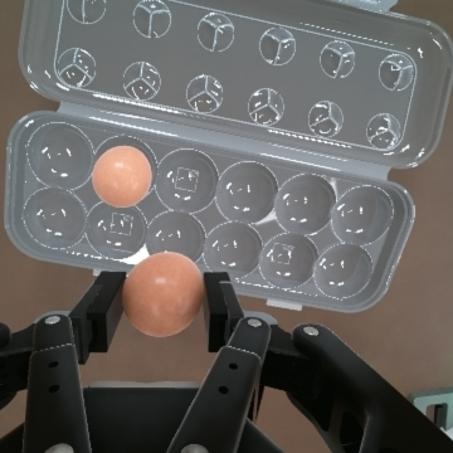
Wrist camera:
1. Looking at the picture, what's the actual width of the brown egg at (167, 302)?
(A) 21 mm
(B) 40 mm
B
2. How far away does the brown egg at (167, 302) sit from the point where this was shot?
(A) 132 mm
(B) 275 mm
A
